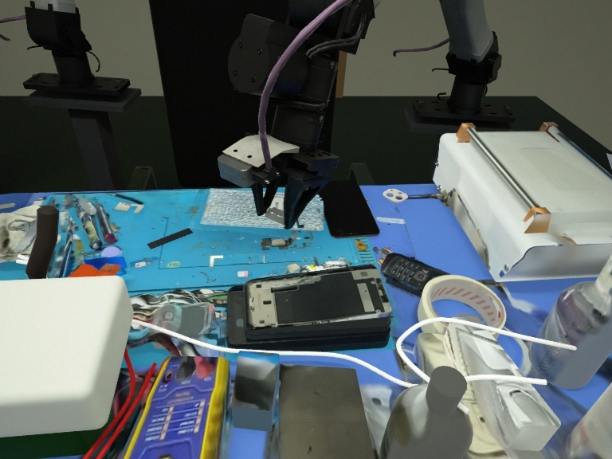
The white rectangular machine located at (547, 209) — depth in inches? ~19 inches
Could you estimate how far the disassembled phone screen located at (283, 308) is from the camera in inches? ~18 inches
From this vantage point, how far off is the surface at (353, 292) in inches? ~18 inches
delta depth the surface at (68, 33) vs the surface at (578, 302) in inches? ~16 inches
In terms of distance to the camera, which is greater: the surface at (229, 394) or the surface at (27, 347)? The surface at (229, 394)
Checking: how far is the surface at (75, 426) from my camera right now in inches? ~13 inches
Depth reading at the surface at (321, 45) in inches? ~17 inches
